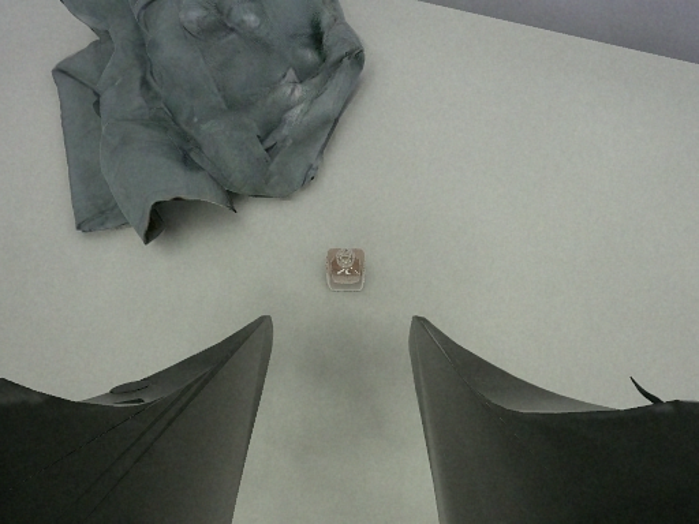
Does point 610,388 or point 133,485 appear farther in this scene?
point 610,388

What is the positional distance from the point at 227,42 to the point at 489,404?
0.272 metres

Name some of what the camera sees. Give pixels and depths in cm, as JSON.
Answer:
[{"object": "crumpled grey cloth", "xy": [149, 127], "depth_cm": 21.6}, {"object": "small cosmetic container", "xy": [341, 268], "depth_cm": 21.2}]

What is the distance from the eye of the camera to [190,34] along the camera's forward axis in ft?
0.722

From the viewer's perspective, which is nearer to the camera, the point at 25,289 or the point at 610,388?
the point at 610,388

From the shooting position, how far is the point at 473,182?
0.283 meters

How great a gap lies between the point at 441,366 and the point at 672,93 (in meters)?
0.414

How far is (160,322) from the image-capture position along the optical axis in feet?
0.786

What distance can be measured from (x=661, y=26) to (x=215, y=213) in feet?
1.611

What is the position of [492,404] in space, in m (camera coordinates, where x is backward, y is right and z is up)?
(-0.064, 0.028, -0.028)

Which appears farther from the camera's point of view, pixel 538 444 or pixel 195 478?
pixel 195 478

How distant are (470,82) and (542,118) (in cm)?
7.7

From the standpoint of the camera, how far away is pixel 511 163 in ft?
0.953

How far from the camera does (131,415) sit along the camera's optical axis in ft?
0.172

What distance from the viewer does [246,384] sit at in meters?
0.111

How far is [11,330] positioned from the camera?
23.7 centimetres

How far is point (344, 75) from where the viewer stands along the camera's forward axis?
280 mm

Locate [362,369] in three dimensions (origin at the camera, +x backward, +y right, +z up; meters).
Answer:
(-0.228, 0.009, -0.075)
